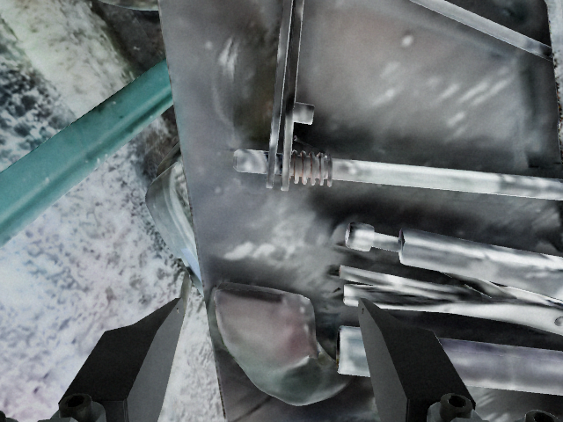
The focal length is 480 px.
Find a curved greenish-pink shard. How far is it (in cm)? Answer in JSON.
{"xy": [280, 360], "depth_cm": 27.8}
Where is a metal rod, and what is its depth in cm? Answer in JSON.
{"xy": [395, 177], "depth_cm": 23.8}
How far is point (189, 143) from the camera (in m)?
0.258
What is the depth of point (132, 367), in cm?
10.0
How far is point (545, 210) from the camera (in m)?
0.259
